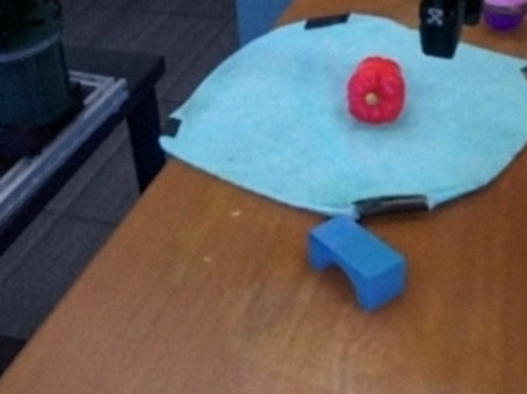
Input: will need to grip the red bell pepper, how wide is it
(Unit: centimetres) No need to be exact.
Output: About 5 centimeters.
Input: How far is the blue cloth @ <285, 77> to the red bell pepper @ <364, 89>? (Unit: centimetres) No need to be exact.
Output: About 12 centimeters.
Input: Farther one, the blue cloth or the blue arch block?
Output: The blue cloth.
